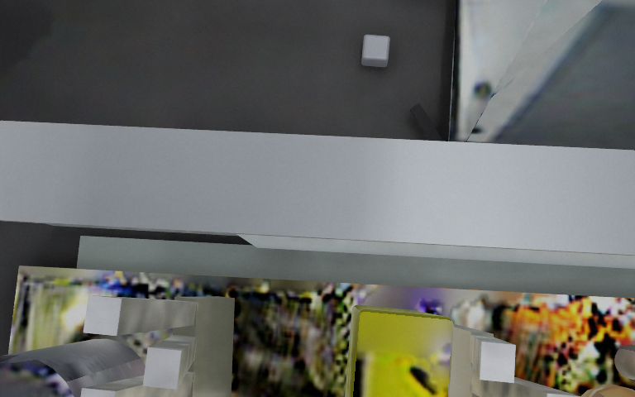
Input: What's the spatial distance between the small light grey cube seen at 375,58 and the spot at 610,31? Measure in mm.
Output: It's about 75mm.
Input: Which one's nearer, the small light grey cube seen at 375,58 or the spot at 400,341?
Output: The spot at 400,341 is nearer the lens.
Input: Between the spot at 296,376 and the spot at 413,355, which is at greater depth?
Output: The spot at 296,376, it's more distant.
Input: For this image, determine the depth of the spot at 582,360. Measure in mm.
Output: Maybe 127mm.
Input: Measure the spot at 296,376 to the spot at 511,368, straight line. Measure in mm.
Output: They're about 65mm apart.
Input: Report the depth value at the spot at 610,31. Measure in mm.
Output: 73mm, roughly.
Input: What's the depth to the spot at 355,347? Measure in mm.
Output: Roughly 88mm.
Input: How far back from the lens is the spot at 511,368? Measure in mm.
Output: Roughly 72mm from the viewpoint.
